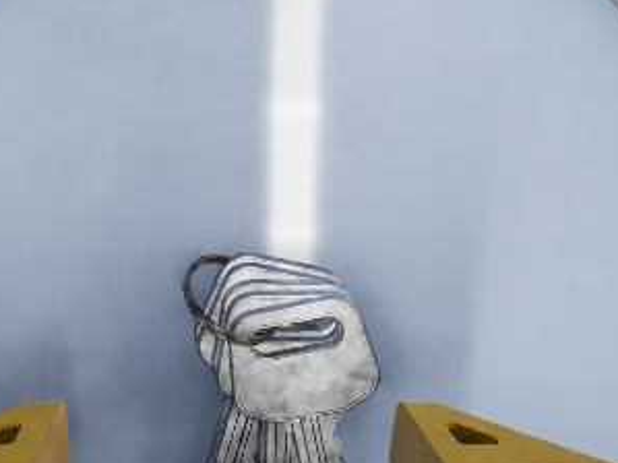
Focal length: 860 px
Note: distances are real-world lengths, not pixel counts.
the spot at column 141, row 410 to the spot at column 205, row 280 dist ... 29mm
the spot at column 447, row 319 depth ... 159mm
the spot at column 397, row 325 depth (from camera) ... 158mm
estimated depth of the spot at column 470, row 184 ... 149mm
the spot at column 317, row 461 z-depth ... 157mm
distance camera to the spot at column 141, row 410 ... 159mm
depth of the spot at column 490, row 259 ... 155mm
